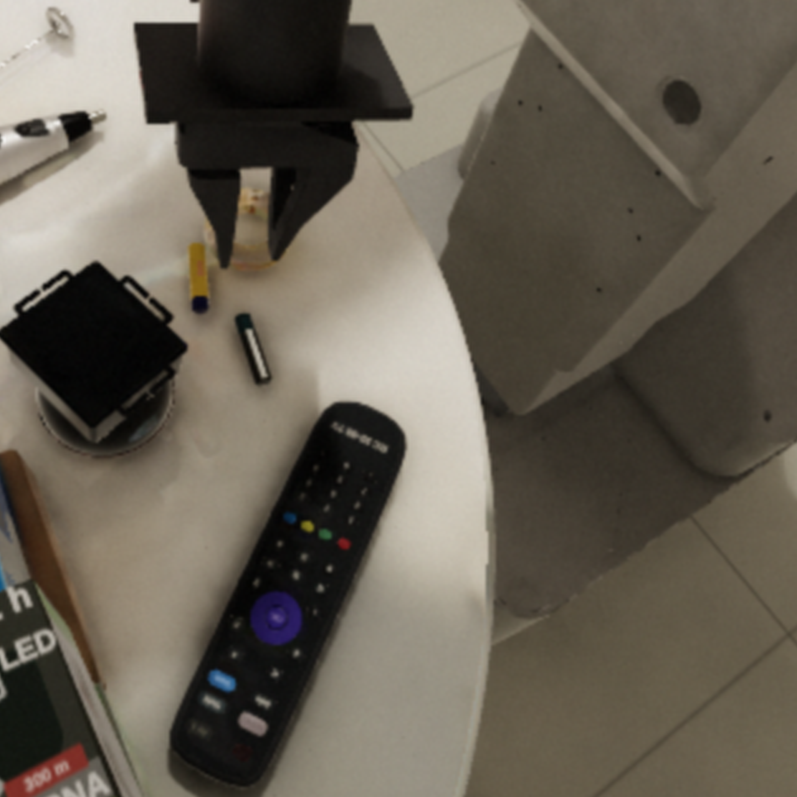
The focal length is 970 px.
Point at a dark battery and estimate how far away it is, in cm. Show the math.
Location: (249, 345)
Edge pixels: (241, 314), (265, 386)
Apparent size = √((265 - 241)² + (386 - 314)²) = 76 px
Actual size ≈ 4.2 cm
Depth = focal length × actual size / apparent size = 970 × 4.2 / 76 = 53.6 cm
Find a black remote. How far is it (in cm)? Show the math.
Location: (266, 689)
Edge pixels: (205, 776), (374, 410)
Apparent size = √((374 - 205)² + (776 - 410)²) = 403 px
Actual size ≈ 18.6 cm
Depth = focal length × actual size / apparent size = 970 × 18.6 / 403 = 44.8 cm
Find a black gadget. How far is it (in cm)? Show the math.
Location: (67, 352)
Edge pixels: (57, 273), (146, 442)
Apparent size = √((146 - 57)² + (442 - 273)²) = 191 px
Actual size ≈ 9.5 cm
Depth = focal length × actual size / apparent size = 970 × 9.5 / 191 = 48.2 cm
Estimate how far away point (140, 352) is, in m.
0.45
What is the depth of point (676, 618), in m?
1.20
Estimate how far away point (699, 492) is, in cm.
101.6
